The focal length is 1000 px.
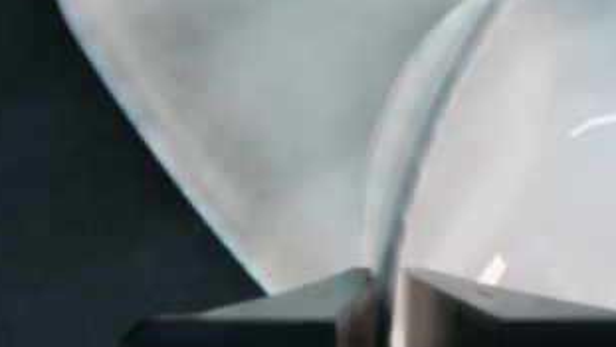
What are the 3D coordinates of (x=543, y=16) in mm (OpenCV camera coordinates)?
(56, -37, 238)

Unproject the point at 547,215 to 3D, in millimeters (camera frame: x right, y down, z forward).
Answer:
(65, 11, 268)

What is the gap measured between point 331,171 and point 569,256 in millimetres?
69

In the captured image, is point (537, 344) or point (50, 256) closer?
point (537, 344)

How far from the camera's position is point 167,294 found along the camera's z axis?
26.7 centimetres

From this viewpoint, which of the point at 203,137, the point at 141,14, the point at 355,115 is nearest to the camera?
the point at 141,14

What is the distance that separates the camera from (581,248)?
26.9cm

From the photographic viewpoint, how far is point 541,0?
9.15 inches

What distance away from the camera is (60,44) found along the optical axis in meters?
0.226

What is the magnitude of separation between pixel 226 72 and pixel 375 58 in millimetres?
40

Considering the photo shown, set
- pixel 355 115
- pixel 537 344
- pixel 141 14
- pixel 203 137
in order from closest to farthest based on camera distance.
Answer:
pixel 537 344, pixel 141 14, pixel 203 137, pixel 355 115

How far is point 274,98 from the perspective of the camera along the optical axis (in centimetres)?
24.4

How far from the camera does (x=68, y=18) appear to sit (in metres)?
0.194

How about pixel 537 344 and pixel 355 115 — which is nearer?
pixel 537 344

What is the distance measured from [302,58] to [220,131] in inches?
1.05

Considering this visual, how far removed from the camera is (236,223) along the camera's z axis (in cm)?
24.1

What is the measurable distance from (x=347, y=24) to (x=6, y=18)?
0.258 ft

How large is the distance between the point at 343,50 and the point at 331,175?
0.034m

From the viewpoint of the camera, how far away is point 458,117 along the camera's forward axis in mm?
227

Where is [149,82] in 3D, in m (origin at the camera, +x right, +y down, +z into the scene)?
(-0.034, -0.019, 0.215)

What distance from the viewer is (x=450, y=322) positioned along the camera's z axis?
15.3 cm

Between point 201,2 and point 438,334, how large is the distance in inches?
3.89

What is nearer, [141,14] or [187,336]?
[187,336]
